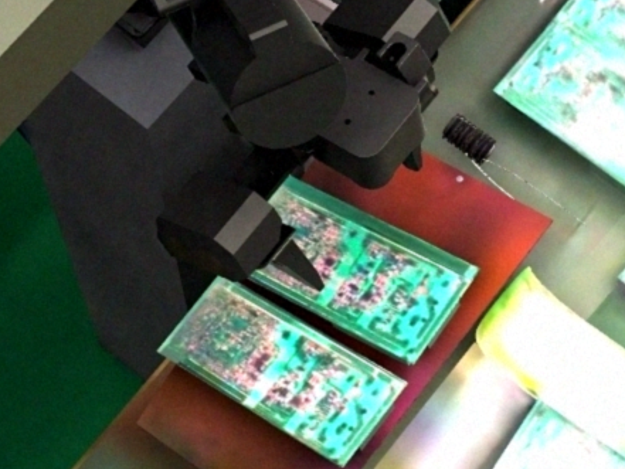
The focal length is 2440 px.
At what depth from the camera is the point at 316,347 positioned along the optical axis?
140.7 cm

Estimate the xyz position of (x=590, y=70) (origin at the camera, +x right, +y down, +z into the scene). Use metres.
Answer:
(0.172, -0.102, 1.507)

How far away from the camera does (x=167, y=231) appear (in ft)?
4.08

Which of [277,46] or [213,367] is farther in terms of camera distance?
[213,367]

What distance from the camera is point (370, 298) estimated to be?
4.642 feet

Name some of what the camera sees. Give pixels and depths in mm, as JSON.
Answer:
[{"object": "pale yellow roll", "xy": [540, 360], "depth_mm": 1428}, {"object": "black ribbed cylinder", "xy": [474, 136], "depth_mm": 1499}, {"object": "green circuit board", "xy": [226, 347], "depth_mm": 1422}]

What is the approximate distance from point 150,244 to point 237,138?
12.7 centimetres

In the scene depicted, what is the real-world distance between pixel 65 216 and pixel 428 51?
2.188 ft

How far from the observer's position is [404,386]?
1.38 metres

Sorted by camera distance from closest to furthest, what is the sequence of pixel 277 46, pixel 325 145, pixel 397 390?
pixel 277 46 → pixel 325 145 → pixel 397 390

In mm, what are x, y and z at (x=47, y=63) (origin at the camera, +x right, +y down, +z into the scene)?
(-59, -38, 538)

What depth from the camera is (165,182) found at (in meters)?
1.62

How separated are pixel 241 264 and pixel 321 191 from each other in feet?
0.79

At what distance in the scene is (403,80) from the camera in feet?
3.98

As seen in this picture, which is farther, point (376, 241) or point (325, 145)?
point (376, 241)

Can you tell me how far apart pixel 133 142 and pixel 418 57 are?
0.40 metres

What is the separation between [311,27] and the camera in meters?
1.14

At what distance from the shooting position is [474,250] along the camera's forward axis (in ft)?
4.72
